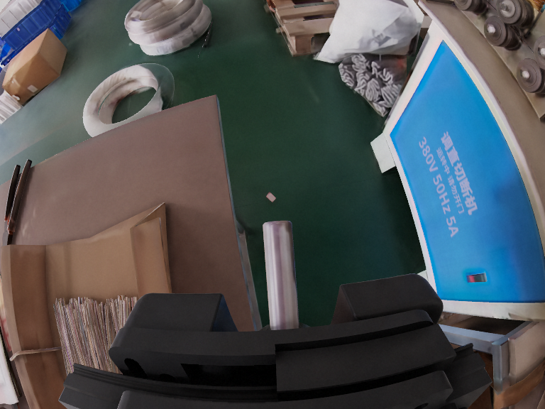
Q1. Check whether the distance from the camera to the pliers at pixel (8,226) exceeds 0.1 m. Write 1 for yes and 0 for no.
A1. 1

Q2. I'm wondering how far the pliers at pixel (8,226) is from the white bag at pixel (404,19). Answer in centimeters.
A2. 123 cm.

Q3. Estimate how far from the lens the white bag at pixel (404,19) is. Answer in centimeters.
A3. 70 cm.

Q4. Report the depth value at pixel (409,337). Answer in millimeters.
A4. 36 mm.

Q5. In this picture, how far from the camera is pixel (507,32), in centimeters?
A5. 28 cm.

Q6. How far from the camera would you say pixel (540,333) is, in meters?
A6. 0.28 m.

